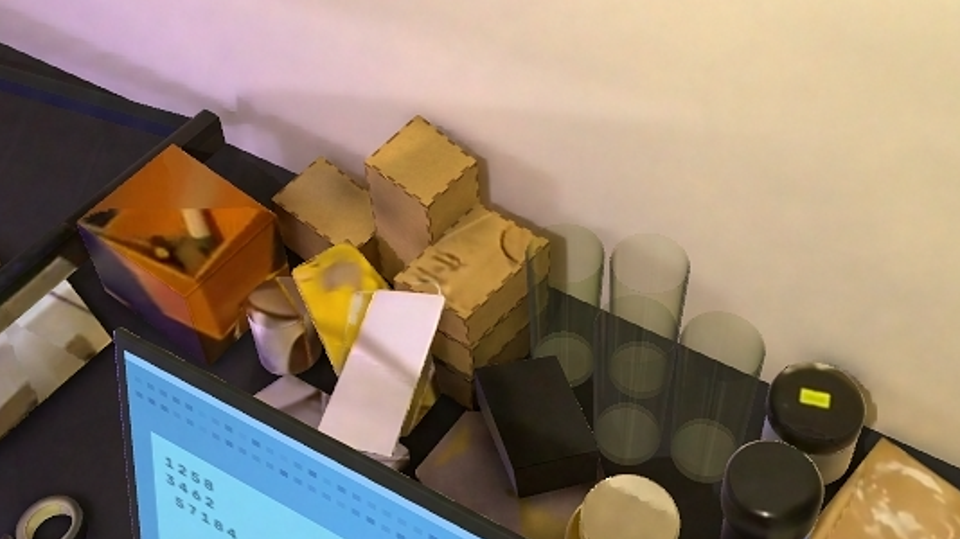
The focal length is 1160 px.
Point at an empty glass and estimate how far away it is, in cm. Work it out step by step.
Position in the image: (639, 353)
Endpoints: (593, 379), (670, 379)
Span in pixels = 670 - 593 = 77 px
True span ~ 5.6 cm
Distance from the camera = focal length * true span / span in pixels = 1160 * 5.6 / 77 = 84.4 cm
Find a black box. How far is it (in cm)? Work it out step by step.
Position in the image: (515, 410)
Endpoints: (511, 361), (565, 488)
Span in pixels = sqrt((565 - 511)**2 + (488 - 361)**2) = 138 px
True span ~ 10.4 cm
Distance from the camera = focal length * true span / span in pixels = 1160 * 10.4 / 138 = 87.4 cm
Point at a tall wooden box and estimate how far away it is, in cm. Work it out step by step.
Position in the image: (439, 189)
Endpoints: (370, 156), (443, 233)
Span in pixels = sqrt((443 - 370)**2 + (233 - 156)**2) = 106 px
True span ~ 8.8 cm
Distance from the camera = focal length * true span / span in pixels = 1160 * 8.8 / 106 = 96.3 cm
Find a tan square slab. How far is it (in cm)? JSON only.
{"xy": [892, 521], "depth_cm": 86.8}
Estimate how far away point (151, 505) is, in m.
0.777
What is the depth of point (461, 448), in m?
0.914
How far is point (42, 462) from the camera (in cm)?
92.3
